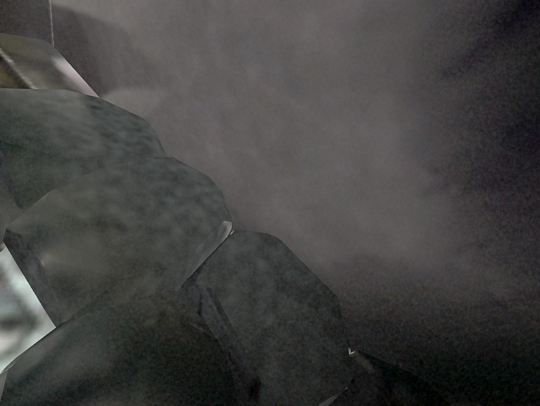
I want to know how far point x=398, y=381 is from point x=280, y=191. In millimeters, please.
Answer:
75 mm
Find the distance between point x=280, y=191 and the camera. In millimeters, please.
Answer:
103 mm
dist point x=158, y=66 to point x=416, y=0 (millimeters)?
Answer:
107 mm
depth of point x=158, y=66
In millimeters, please.
Answer:
121 mm
Is point x=28, y=271 farther from the camera than point x=81, y=151? Yes or no?
Answer:
no
For this image, determine the depth of point x=398, y=381. In millimeters, please.
Answer:
87 mm
Report the depth value at point x=416, y=0. In millimeters, please.
Answer:
63 mm
